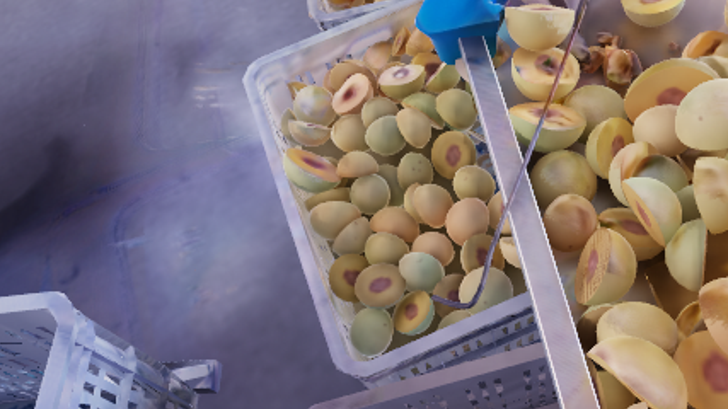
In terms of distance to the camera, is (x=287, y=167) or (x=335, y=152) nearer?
(x=287, y=167)

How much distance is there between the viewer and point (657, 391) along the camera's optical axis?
393mm

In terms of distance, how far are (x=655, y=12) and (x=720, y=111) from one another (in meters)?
0.211

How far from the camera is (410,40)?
2.989 ft

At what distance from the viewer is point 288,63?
957 millimetres

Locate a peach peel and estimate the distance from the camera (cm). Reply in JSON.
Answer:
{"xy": [621, 74], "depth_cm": 61.6}

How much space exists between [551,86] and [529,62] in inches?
1.67

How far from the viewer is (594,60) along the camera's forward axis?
2.117 feet

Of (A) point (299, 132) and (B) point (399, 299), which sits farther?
(A) point (299, 132)

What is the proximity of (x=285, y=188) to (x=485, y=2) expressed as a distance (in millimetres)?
350

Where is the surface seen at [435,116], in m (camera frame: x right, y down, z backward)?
(0.099, -0.122, -0.850)

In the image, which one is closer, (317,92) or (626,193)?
(626,193)

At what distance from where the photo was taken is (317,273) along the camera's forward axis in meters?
0.749

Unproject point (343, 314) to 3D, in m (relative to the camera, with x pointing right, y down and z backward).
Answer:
(-0.025, 0.142, -0.806)

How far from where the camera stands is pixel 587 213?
53.6cm

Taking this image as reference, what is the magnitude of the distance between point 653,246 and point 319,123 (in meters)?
0.556

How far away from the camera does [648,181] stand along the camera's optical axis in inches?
19.00

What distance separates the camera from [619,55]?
61.3 cm
